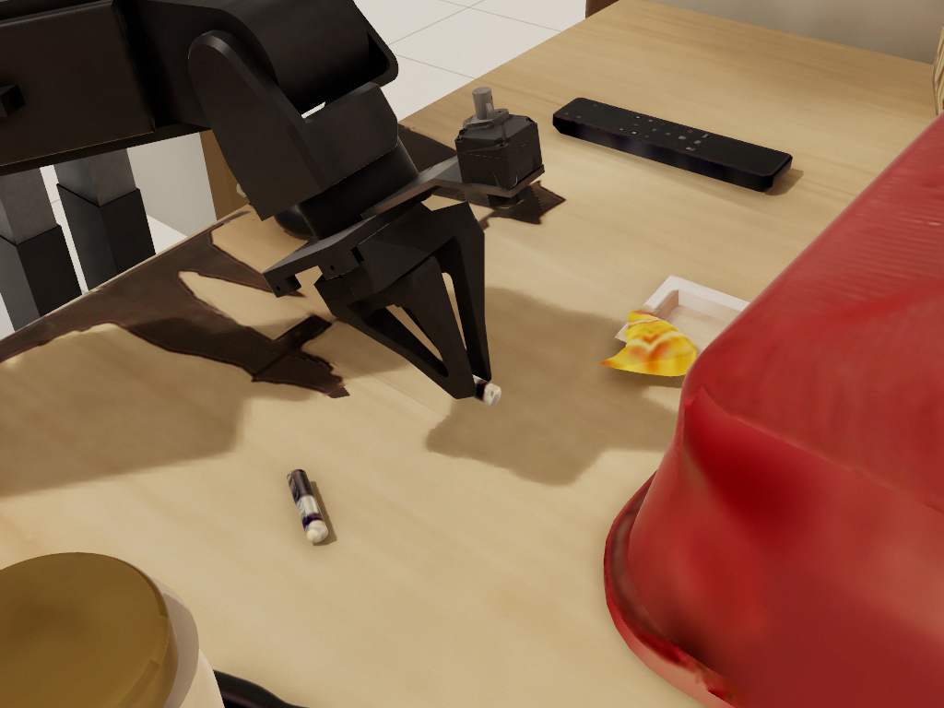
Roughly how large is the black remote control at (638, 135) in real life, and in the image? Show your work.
Physical span ≈ 18.9 cm
Opposite edges: (554, 112), (783, 175)
Apparent span = sqrt((783 - 554)^2 + (175 - 112)^2) = 238 px
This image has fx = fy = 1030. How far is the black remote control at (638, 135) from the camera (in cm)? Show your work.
Depth = focal length * physical span / apparent span = 1030 * 18.9 / 238 = 81.8 cm
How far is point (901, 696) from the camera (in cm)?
37.2
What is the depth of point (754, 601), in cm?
39.9
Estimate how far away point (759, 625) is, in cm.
40.1
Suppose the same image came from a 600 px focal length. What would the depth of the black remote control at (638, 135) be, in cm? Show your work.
Depth = focal length * physical span / apparent span = 600 * 18.9 / 238 = 47.6 cm
